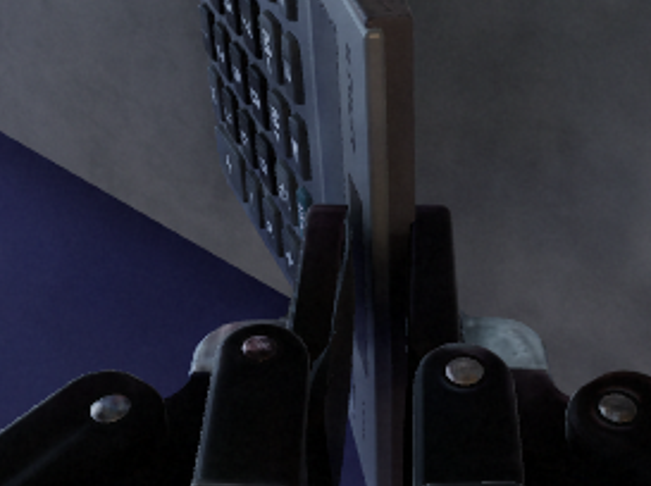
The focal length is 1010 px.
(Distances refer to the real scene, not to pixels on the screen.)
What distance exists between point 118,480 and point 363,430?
0.08 meters

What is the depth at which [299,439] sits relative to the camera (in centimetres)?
11.8

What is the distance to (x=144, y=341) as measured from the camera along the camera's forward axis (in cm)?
35.7

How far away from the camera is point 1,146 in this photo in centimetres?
43.5

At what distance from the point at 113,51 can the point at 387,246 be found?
188 mm

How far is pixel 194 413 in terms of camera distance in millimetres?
131

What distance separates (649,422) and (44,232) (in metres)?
0.32

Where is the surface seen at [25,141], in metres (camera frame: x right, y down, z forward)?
(-0.106, -0.037, 0.370)

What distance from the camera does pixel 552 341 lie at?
27.3cm

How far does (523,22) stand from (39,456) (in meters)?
0.15

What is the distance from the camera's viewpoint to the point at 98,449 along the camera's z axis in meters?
0.12

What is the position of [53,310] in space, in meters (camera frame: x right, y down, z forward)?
(-0.094, 0.023, 0.365)

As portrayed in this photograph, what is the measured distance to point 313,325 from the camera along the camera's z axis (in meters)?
0.14

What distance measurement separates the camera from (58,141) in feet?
1.18

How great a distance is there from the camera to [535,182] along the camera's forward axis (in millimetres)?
249

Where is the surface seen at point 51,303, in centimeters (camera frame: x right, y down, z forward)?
(-9.5, 2.1, 36.7)

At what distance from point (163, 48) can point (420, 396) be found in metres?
0.21

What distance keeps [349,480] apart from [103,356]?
9.4 centimetres
